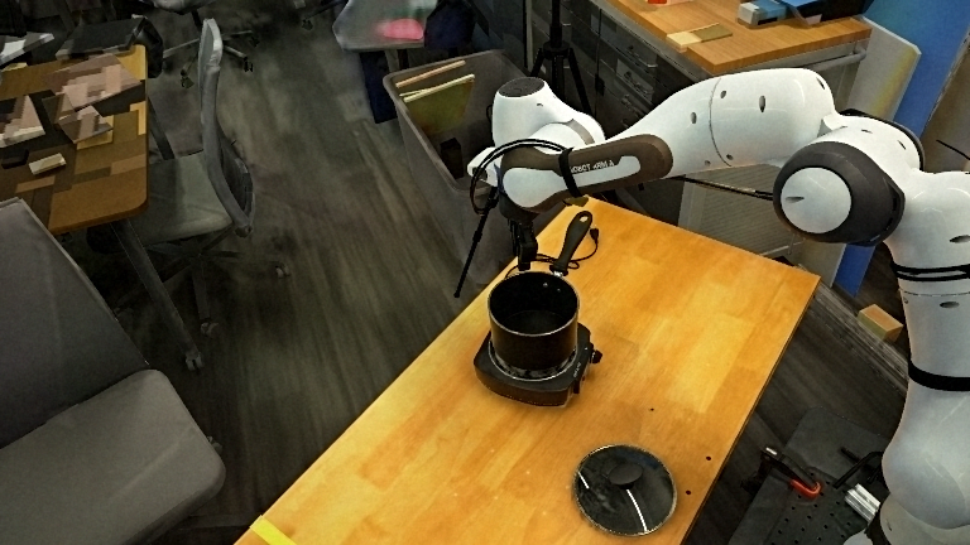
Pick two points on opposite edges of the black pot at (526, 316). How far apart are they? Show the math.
Physical span: about 14.7 cm
Edge pixels: (497, 283), (577, 293)
Apparent span = sqrt((577 - 497)^2 + (293 - 283)^2) = 81 px
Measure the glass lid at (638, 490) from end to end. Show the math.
Physical span: about 16.7 cm
Edge pixels: (573, 490), (675, 490)
Apparent span = 675 - 573 = 102 px
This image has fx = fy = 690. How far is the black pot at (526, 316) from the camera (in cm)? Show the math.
Distance from the camera = focal length * physical span / apparent span = 690 * 14.7 / 81 = 125.2 cm
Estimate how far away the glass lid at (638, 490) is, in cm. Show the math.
Distance from the camera = focal length * physical span / apparent span = 690 * 16.7 / 102 = 113.0 cm
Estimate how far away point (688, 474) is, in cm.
116.4
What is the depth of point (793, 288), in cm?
147.5
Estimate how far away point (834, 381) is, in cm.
218.4
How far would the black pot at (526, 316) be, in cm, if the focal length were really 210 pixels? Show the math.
Distance from the camera = focal length * physical span / apparent span = 210 * 14.7 / 81 = 38.1 cm
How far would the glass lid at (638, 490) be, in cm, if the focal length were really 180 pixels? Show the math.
Distance from the camera = focal length * physical span / apparent span = 180 * 16.7 / 102 = 29.5 cm
